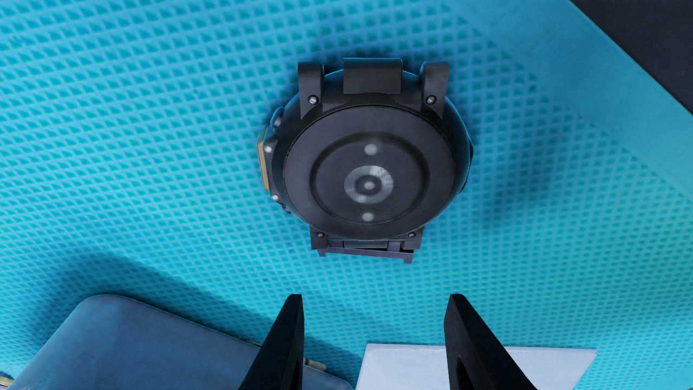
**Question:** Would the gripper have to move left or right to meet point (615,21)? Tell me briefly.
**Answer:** Right!

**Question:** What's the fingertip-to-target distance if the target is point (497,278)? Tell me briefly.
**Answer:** Roughly 4.9 centimetres.

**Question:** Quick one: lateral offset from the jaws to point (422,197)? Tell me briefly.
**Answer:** That's 1.0 centimetres right.

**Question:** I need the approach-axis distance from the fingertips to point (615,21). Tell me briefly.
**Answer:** Something like 2.3 centimetres.

